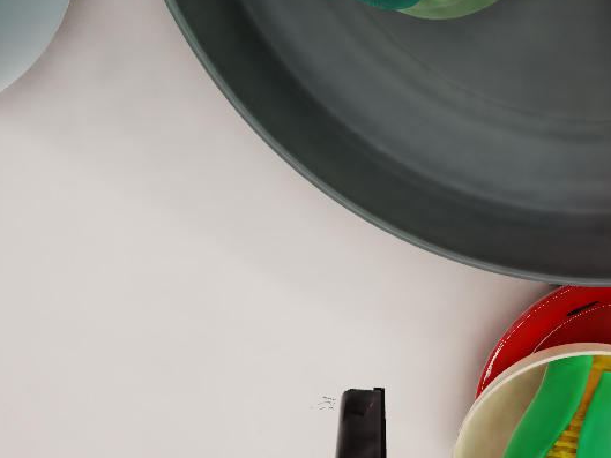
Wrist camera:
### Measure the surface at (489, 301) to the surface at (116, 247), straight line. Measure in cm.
11.5 cm

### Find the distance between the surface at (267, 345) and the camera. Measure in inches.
12.3 in

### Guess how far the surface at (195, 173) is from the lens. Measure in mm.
300 mm

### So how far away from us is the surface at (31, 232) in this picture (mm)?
308 mm

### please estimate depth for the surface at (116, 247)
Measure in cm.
30.8 cm

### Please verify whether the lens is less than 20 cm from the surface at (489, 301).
nope

